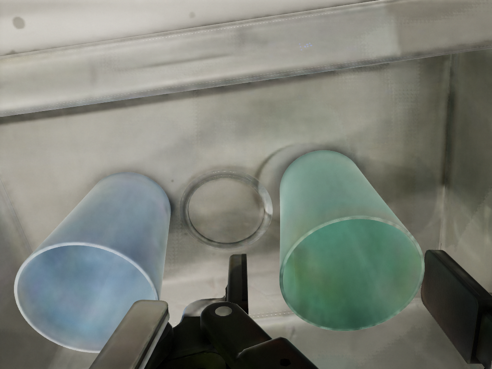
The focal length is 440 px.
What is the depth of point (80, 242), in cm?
14.0
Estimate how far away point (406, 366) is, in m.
0.207
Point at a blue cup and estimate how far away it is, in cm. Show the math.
Location: (74, 267)
Edges: (41, 334), (168, 198)
Span in pixels = sqrt((168 - 41)^2 + (334 - 198)^2) = 186 px
True span: about 7.3 cm
Distance from the camera = focal length * true span / span in pixels = 440 * 7.3 / 186 = 17.3 cm
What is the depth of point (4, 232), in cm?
20.3
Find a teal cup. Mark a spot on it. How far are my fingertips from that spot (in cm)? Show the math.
Where the fingertips would meet: at (332, 267), depth: about 16.9 cm
Teal cup: at (333, 275), depth: about 17.9 cm
Ahead = object depth - fingertip depth = 17.9 - 16.9 = 1.0 cm
Right of the fingertips: about 0.2 cm
Down from the fingertips: about 0.5 cm
Straight-line distance = sqrt(ahead^2 + right^2 + down^2) = sqrt(1.0^2 + 0.2^2 + 0.5^2) = 1.1 cm
